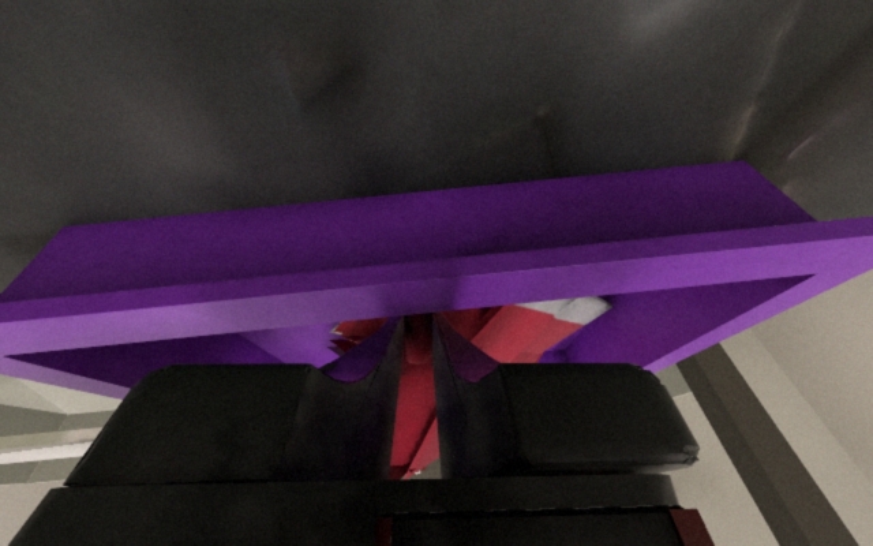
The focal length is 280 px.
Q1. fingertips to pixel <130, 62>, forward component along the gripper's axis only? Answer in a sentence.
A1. In the pointing direction, the distance still to close between the jaws and pixel <130, 62> is 24 mm.

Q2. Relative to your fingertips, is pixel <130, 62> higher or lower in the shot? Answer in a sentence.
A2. In the shot, pixel <130, 62> appears higher than the fingertips.

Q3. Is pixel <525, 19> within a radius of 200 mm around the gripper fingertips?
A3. Yes.

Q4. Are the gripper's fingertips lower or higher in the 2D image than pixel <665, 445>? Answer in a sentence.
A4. The gripper's fingertips are higher in the 2D image.

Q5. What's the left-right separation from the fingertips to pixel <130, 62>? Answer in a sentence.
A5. To line the gripper up with pixel <130, 62>, it needs to move 83 mm left.

